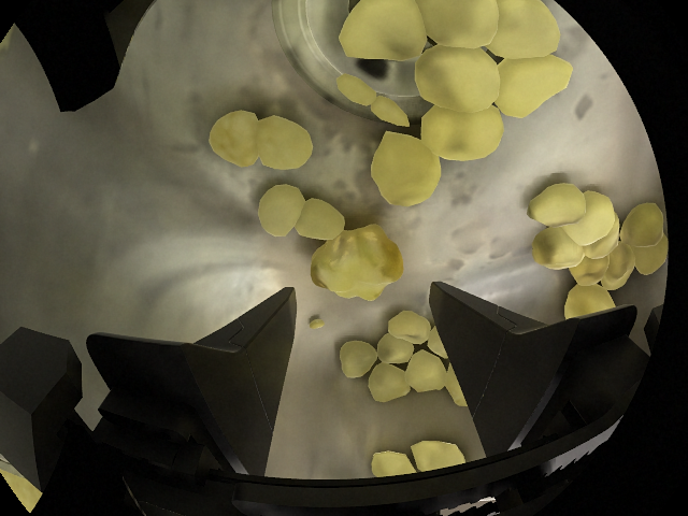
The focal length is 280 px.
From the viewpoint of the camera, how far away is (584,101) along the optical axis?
6.8 cm

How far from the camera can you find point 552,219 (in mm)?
105

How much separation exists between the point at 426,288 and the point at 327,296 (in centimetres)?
6.7

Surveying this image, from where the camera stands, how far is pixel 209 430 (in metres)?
0.05

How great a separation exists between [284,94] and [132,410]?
0.329ft

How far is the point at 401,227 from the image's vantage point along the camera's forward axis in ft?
0.45

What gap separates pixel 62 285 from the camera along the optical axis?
0.08m

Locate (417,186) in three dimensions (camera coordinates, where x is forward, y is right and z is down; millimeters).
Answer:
(96, 26, -26)

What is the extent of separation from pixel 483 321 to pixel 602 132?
0.10 m

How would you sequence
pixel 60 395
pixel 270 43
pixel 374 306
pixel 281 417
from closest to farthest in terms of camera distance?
pixel 60 395, pixel 270 43, pixel 281 417, pixel 374 306

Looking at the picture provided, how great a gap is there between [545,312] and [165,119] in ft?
0.81

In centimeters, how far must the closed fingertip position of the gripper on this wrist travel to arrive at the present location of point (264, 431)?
6.5

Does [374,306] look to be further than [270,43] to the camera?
Yes

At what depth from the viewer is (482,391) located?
0.237 ft

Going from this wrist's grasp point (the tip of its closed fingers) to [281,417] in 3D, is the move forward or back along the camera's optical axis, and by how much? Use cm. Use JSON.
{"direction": "forward", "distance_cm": 5.3}

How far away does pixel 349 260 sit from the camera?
121 millimetres

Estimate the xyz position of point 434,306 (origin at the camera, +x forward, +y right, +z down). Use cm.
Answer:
(10.7, 3.7, 2.0)

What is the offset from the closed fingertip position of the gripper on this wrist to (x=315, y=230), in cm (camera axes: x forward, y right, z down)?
(0.6, -2.1, -2.8)

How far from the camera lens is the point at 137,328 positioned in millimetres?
106

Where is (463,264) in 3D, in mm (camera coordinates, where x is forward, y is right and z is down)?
(158, 72, 4)

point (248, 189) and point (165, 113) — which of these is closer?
point (165, 113)

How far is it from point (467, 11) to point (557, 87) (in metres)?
0.04

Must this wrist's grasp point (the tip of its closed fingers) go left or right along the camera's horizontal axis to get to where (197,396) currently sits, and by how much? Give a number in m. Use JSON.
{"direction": "left", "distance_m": 0.035}

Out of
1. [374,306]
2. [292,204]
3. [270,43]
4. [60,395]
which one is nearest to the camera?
[60,395]

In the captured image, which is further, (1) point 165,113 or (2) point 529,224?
(2) point 529,224

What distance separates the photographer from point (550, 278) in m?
0.15

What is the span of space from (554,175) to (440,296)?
0.08 m
